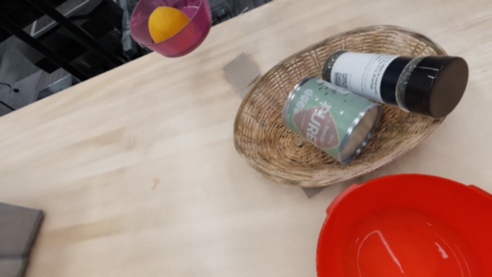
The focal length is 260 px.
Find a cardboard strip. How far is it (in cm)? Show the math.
Location: (241, 69)
Edges: (232, 84), (255, 66)
Apparent size = sqrt((255 - 232)^2 + (84 - 66)^2) = 29 px
True size ≈ 4.4 cm
Distance from the camera = focal length * true size / apparent size = 260 * 4.4 / 29 = 39.4 cm
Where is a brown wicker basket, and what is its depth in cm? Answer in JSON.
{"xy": [282, 173], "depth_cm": 27.4}
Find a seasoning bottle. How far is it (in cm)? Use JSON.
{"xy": [376, 81], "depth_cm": 23.6}
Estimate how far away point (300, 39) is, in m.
0.387
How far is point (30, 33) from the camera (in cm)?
143.1
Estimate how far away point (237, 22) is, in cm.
45.3
